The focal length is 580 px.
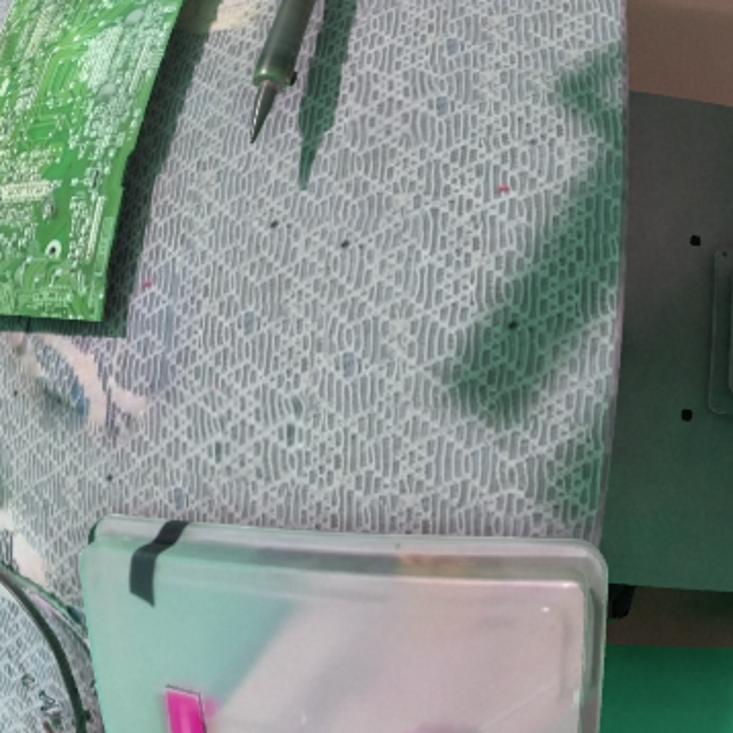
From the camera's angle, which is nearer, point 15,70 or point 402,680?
point 402,680

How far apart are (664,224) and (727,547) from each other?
35.0cm

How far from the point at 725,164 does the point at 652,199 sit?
0.343 feet

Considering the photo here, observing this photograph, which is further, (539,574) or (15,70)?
(15,70)

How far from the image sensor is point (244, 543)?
0.170 m

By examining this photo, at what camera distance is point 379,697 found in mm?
143

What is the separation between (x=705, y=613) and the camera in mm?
752

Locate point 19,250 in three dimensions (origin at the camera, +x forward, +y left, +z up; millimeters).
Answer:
(204, 140, 49)

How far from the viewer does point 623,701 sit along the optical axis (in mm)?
588

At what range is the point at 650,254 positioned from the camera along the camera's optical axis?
552mm

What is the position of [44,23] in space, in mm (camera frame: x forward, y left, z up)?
(215, 155, 162)

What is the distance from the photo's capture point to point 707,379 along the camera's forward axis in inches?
20.58

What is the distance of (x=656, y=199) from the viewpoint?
55.6 cm

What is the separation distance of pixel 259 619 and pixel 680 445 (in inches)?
19.99

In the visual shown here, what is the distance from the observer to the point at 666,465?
0.526m

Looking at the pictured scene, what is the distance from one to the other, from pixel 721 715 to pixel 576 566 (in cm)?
63.8
